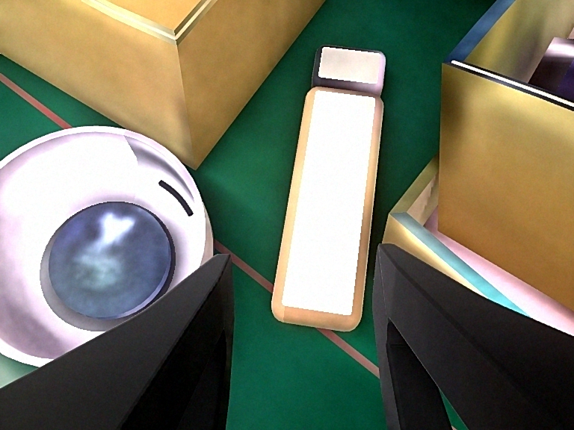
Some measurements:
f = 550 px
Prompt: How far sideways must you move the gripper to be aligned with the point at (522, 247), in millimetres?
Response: About 51 millimetres right.

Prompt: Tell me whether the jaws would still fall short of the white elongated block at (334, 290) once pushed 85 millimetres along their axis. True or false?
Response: False

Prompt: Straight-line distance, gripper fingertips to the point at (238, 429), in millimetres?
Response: approx 66 millimetres

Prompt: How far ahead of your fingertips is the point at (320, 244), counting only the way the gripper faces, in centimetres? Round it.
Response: Roughly 5 centimetres.

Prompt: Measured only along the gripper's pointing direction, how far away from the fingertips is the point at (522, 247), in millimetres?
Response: The point at (522, 247): 23 millimetres.

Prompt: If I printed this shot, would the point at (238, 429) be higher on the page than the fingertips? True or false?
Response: False.

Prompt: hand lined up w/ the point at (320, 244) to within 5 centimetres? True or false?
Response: True

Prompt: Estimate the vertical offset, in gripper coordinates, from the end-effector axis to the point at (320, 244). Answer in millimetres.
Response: The gripper should go 23 millimetres down.

